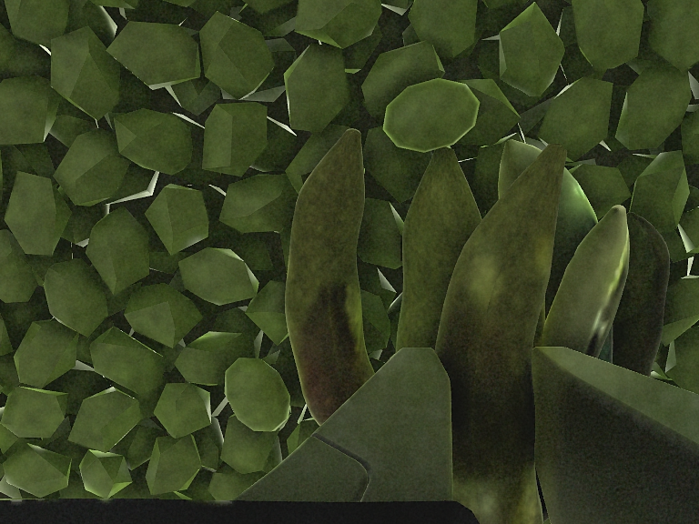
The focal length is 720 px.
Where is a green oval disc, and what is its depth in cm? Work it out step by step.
Position in the image: (445, 121)
Opposite edges: (383, 128), (479, 101)
Apparent span = sqrt((479 - 383)^2 + (128 - 101)^2) = 100 px
Actual span ≈ 1.4 cm
Distance from the camera = focal length * actual span / apparent span = 720 * 1.4 / 100 = 10.1 cm
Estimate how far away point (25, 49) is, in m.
0.106
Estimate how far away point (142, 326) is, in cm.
11.5
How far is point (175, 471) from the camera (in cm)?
12.3
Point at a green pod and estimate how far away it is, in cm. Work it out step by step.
Position in the image: (340, 196)
Opposite edges: (286, 279), (357, 275)
Apparent span = sqrt((357 - 286)^2 + (279 - 275)^2) = 71 px
Actual span ≈ 1.0 cm
Distance from the camera = focal length * actual span / apparent span = 720 * 1.0 / 71 = 10.1 cm
